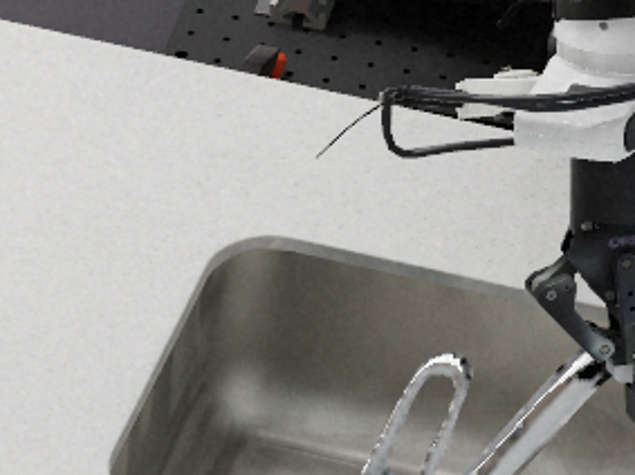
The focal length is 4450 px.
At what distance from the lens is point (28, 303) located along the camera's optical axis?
271.7cm

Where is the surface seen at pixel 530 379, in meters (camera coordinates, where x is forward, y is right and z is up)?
(2.799, 0.134, -0.090)

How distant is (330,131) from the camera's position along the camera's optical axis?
2859 millimetres

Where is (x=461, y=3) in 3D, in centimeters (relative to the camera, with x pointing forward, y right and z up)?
(318.5, 10.3, 16.8)

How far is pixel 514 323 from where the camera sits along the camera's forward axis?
277.4cm

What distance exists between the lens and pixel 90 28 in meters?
3.166

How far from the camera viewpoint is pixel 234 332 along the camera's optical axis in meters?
2.836

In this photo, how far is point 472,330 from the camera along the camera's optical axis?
278.8 centimetres

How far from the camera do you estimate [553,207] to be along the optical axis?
2.809m

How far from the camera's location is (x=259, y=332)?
284.0 cm

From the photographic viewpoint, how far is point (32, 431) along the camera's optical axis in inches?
103.52

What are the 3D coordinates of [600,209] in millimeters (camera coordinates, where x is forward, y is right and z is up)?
(2412, 153, 15)
